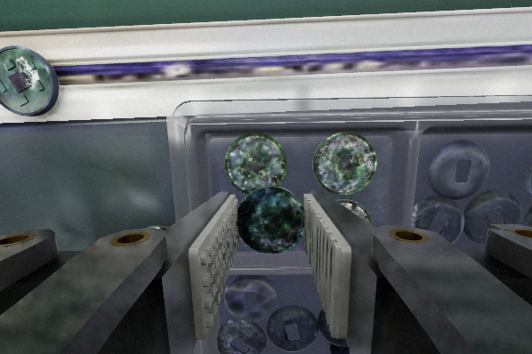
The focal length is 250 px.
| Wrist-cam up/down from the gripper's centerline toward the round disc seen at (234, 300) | down |
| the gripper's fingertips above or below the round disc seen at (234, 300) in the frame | above |
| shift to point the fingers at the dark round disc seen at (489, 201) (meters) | 0.10 to the right, 0.00 up |
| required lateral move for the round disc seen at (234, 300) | left |
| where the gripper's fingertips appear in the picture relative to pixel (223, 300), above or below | above |
